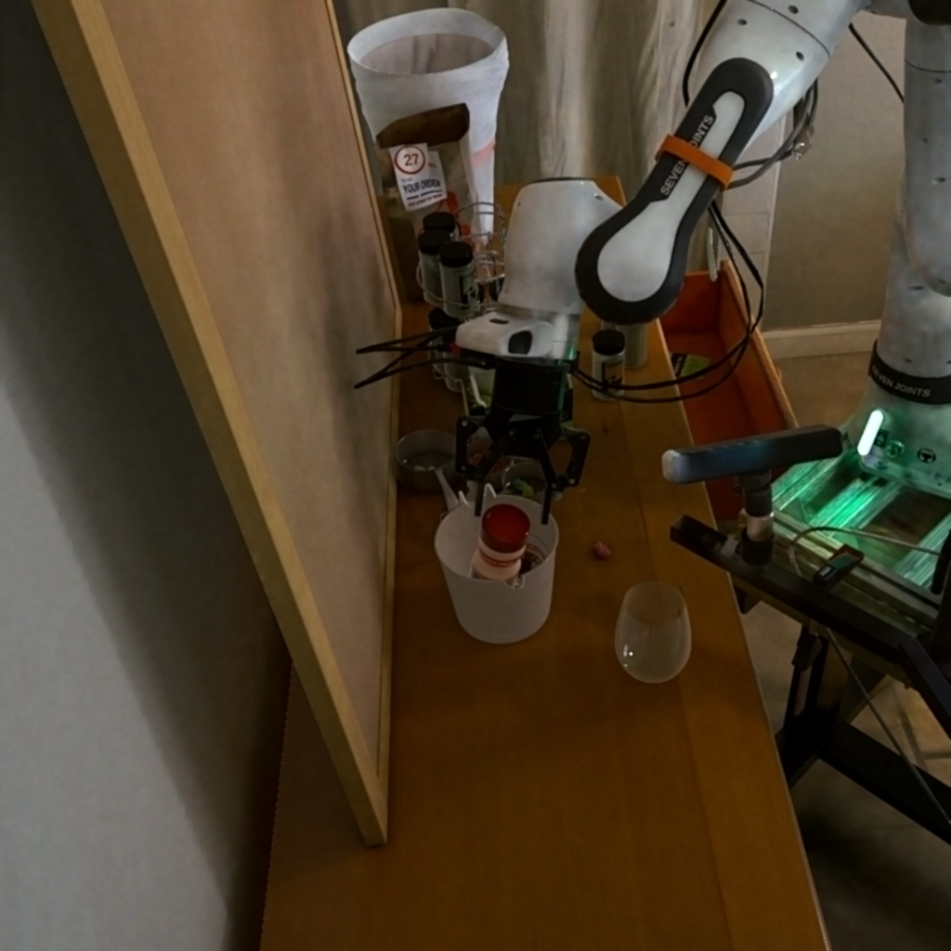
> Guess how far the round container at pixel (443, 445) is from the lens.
1.5 m
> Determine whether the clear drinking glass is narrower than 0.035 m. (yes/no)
No
